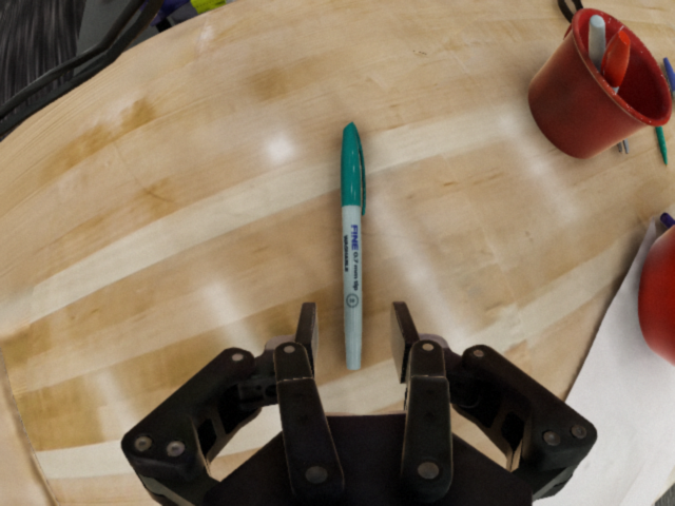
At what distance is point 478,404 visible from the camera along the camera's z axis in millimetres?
114

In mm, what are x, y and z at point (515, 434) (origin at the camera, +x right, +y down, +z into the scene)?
(61, 63, 94)

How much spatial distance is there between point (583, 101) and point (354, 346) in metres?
0.20

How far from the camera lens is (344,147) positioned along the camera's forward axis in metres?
0.19

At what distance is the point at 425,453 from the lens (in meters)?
0.07

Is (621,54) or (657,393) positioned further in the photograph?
(657,393)

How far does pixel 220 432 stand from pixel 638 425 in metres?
0.31

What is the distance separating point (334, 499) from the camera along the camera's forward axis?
0.197 feet

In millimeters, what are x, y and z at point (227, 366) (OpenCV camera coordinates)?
(-38, 39, 106)

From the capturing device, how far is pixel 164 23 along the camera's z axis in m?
0.26

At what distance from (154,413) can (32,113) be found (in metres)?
0.13

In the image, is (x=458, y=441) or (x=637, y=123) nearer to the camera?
(x=458, y=441)

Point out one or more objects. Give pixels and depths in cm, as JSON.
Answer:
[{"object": "green capped marker", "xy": [351, 275], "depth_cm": 18.3}]

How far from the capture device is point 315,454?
68mm

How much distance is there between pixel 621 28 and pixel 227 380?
1.016 ft

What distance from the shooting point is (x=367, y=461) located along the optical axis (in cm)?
7.4

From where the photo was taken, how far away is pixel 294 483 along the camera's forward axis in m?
0.06

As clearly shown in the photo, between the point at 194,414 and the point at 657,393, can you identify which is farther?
the point at 657,393
